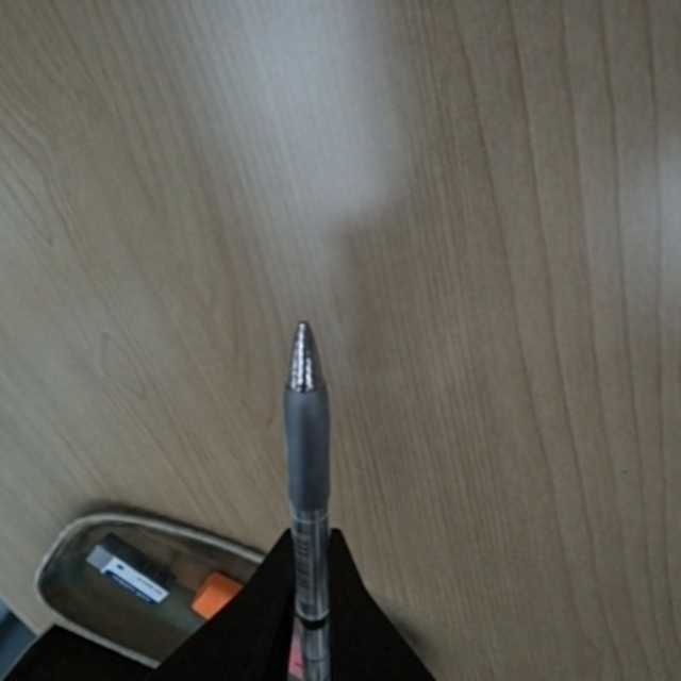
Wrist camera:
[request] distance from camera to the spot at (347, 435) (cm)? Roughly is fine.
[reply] ~17cm
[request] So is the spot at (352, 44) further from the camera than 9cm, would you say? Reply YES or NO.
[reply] YES
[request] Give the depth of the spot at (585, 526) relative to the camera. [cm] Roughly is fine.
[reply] ~17cm
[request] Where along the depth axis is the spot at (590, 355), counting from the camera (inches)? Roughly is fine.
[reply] ~5in
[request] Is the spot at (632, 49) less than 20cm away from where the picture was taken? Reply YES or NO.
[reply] YES
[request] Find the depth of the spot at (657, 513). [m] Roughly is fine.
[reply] ~0.16m
